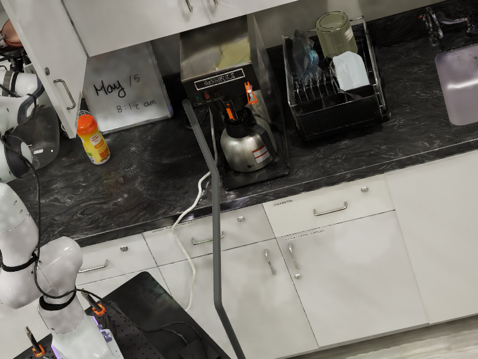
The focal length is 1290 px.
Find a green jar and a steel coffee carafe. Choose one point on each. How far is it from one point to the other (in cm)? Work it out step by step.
Green jar: pixel (331, 35), depth ≈ 413.1 cm
Steel coffee carafe: pixel (251, 141), depth ≈ 399.7 cm
Difference in the image plane ≈ 43.1 cm
Depth difference = 413.1 - 399.7 = 13.4 cm
Distance = √(difference in the image plane² + depth difference²) = √(43.1² + 13.4²) = 45.1 cm
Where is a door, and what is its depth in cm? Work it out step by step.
Position in the image: (327, 272)
Edges: (297, 293), (412, 265)
Size in the image = √((412 - 297)² + (293 - 265)²) = 118 px
True size ≈ 39.0 cm
Depth = focal length · true size / size in the image = 1290 · 39.0 / 118 = 426.4 cm
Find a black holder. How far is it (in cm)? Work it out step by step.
Position in the image: (348, 109)
Edges: (298, 123), (378, 102)
Size in the image = √((378 - 298)² + (123 - 102)²) = 83 px
True size ≈ 25.5 cm
Depth = focal length · true size / size in the image = 1290 · 25.5 / 83 = 396.3 cm
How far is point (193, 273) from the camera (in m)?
4.182
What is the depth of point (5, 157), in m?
3.326
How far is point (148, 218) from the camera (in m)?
4.064
